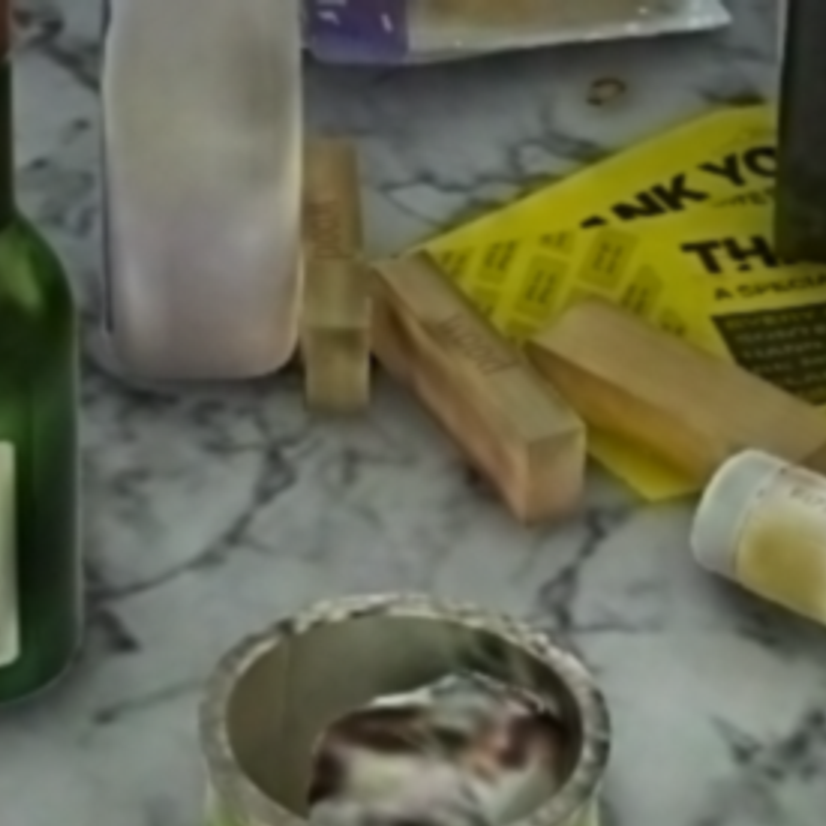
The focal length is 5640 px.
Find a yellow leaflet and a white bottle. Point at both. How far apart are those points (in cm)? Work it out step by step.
Yellow leaflet: at (740, 142), depth ≈ 139.6 cm
White bottle: at (202, 139), depth ≈ 125.4 cm
Difference in the image plane ≈ 11.7 cm
Depth difference = 139.6 − 125.4 = 14.2 cm
Straight-line distance = √(difference in the image plane² + depth difference²) = √(11.7² + 14.2²) = 18.4 cm
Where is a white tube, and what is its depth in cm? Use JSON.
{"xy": [815, 572], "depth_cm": 124.3}
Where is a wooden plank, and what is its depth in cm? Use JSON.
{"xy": [533, 470], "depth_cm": 126.9}
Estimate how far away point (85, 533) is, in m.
1.267
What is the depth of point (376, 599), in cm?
115.8
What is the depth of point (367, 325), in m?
1.291
